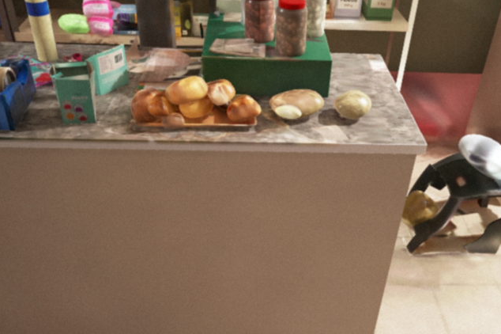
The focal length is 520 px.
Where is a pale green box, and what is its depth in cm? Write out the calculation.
Pixel: (74, 89)
Endpoints: (71, 61), (75, 124)
Size in the image = √((75 - 71)² + (124 - 61)²) = 63 px
Physical size ≈ 16.2 cm
Distance = focal length × physical size / size in the image = 520 × 16.2 / 63 = 133.7 cm
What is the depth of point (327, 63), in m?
1.443
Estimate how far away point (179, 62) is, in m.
1.610
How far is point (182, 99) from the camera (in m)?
1.306
